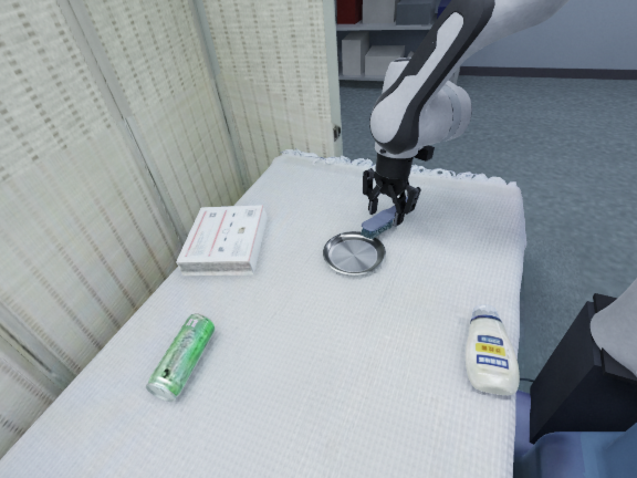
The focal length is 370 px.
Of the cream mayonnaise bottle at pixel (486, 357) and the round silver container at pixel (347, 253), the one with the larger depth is the round silver container.
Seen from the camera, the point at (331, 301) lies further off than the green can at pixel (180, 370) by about 0.15 metres.
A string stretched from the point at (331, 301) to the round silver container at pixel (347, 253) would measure 0.14 metres.
